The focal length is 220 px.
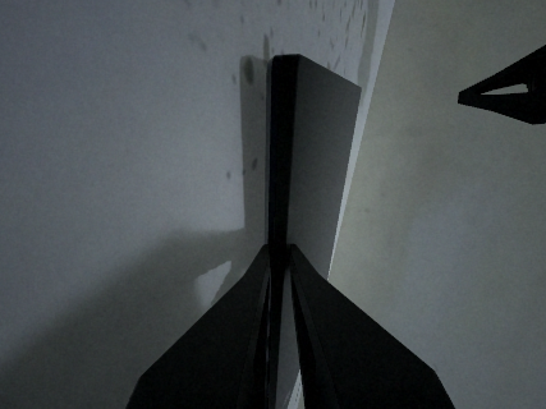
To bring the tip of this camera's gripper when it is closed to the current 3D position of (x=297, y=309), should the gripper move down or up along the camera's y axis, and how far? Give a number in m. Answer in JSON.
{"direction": "down", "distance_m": 0.020}

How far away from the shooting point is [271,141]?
8.7cm

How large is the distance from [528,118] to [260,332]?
34.1 cm

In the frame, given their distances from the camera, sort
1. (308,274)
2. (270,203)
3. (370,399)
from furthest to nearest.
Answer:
(270,203) → (308,274) → (370,399)

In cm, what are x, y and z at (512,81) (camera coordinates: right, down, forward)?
(26.6, -13.9, 24.3)

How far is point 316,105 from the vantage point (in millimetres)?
101

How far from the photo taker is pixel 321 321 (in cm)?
5.4

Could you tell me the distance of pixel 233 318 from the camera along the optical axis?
56mm

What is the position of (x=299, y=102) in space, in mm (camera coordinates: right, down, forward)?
(10, -38, 81)

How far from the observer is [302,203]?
0.377 ft

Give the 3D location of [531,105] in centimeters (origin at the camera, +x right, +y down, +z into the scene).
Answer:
(25.6, -10.0, 21.7)

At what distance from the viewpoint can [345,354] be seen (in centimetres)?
4.4

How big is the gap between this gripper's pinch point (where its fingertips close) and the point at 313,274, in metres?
0.039

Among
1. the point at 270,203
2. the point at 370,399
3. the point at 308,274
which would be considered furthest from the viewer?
the point at 270,203

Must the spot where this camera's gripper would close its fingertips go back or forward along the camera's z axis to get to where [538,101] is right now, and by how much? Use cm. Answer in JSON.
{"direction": "forward", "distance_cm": 9.4}

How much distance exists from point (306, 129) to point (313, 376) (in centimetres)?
9.5

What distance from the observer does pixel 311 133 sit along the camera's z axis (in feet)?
0.337

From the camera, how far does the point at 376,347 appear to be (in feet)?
0.149

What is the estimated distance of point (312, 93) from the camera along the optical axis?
0.092m

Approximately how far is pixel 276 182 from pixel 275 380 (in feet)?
0.474

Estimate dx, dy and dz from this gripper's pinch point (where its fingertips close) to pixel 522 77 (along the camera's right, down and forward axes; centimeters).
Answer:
(26.9, -16.5, 12.4)

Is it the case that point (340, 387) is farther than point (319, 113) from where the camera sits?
No

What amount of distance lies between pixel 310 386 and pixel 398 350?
1.99 inches

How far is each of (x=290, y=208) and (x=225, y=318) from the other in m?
0.054

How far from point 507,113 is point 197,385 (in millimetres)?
361

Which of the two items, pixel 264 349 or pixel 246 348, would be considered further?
pixel 264 349

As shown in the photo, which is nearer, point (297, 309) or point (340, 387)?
point (340, 387)
